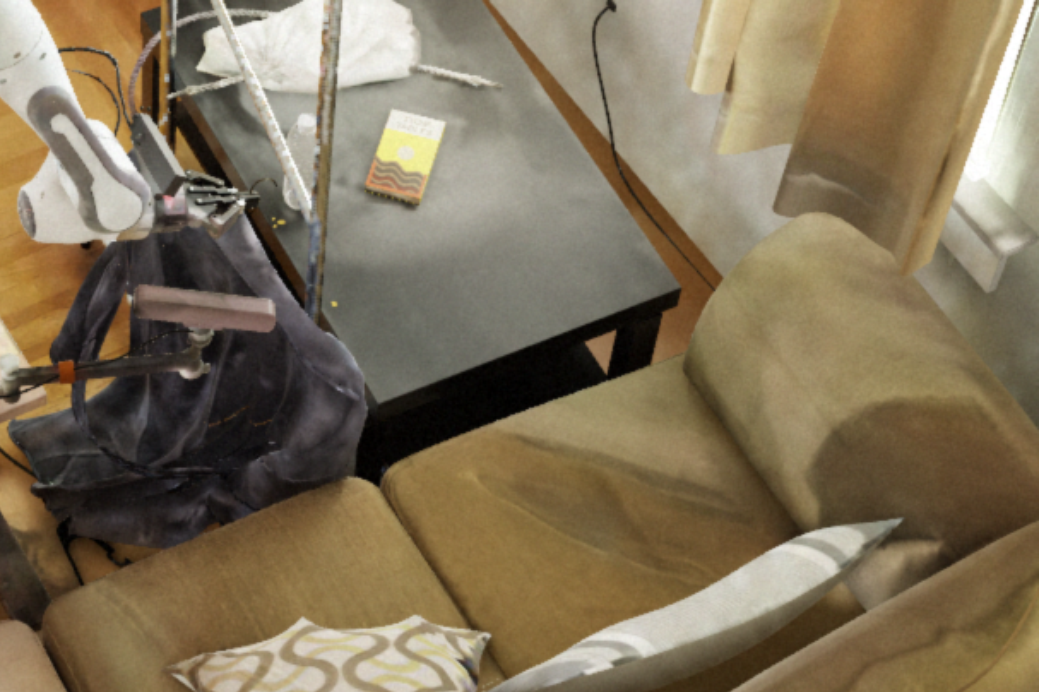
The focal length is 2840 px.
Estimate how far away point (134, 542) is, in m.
4.721
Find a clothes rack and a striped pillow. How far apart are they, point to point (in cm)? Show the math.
Clothes rack: at (324, 139), depth ≈ 392.8 cm
Striped pillow: at (813, 572), depth ≈ 404.2 cm
Difference in the image plane ≈ 92.3 cm
Depth difference = 404.2 − 392.8 = 11.4 cm
Straight-line distance = √(difference in the image plane² + depth difference²) = √(92.3² + 11.4²) = 93.0 cm
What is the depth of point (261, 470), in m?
4.392
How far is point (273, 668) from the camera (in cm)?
392.7
